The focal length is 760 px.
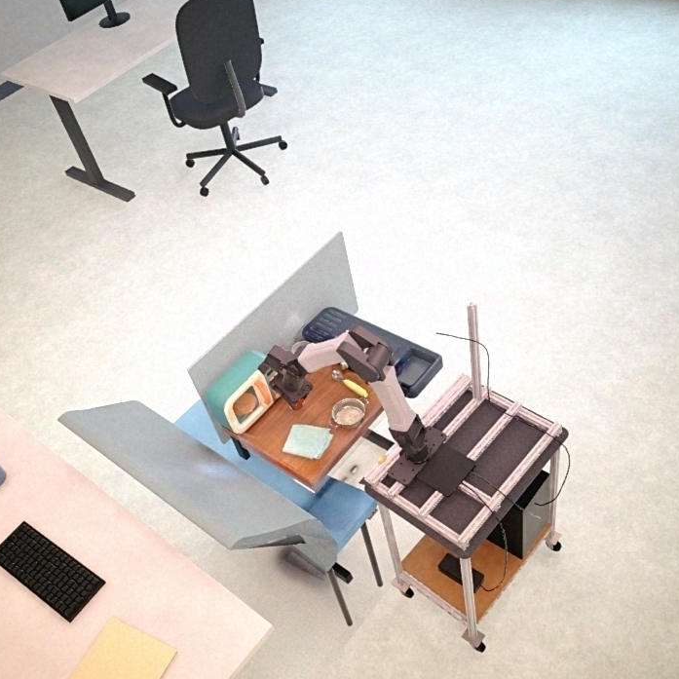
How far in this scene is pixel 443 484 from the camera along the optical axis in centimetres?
203.8

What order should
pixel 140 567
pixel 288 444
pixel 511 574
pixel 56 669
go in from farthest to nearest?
pixel 511 574 → pixel 288 444 → pixel 140 567 → pixel 56 669

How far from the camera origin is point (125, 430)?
2246 mm

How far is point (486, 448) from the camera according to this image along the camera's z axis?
2149 mm

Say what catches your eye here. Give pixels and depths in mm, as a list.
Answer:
- silver pot (349, 408): 2285 mm
- blue cloth (319, 441): 2210 mm
- keyboard (22, 554): 2064 mm

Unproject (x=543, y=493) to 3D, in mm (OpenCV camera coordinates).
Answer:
(617, 466, 2293)

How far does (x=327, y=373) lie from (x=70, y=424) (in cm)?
78.7

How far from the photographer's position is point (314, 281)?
8.114ft

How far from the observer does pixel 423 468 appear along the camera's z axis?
2.087 m

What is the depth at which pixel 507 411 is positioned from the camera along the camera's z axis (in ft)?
7.141

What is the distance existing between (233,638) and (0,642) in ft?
2.030

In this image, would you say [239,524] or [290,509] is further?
[290,509]

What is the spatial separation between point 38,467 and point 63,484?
0.126 meters

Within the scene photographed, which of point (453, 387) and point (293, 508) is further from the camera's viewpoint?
point (453, 387)

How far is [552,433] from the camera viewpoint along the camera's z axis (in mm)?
2100

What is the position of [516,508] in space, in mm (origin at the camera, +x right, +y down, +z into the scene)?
(517, 492, 2207)

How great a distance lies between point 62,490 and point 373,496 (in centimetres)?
91.8

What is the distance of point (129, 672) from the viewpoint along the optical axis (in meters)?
1.795
